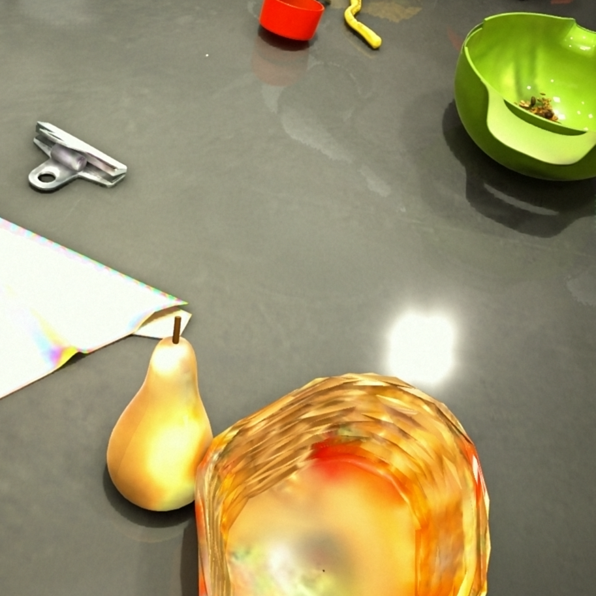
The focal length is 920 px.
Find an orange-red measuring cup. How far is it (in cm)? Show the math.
Location: (288, 15)
Edge pixels: (263, 4), (319, 18)
Size in the image = √((319 − 263)² + (18 − 4)²) = 58 px
Real size ≈ 6.0 cm
Distance from the camera = focal length × real size / size in the image = 920 × 6.0 / 58 = 95.2 cm
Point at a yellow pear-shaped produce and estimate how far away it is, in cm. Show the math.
Location: (171, 451)
Edge pixels: (140, 506), (191, 345)
Size in the image = √((191 − 140)² + (506 − 345)²) = 169 px
Real size ≈ 10.3 cm
Distance from the camera = focal length × real size / size in the image = 920 × 10.3 / 169 = 56.1 cm
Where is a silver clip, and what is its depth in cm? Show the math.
Location: (74, 155)
Edge pixels: (47, 156), (126, 169)
Size in the image = √((126 − 47)² + (169 − 156)²) = 80 px
Real size ≈ 6.9 cm
Distance from the camera = focal length × real size / size in the image = 920 × 6.9 / 80 = 79.3 cm
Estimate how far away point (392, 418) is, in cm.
59.7
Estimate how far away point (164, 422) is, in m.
0.53
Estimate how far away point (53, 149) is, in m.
0.76
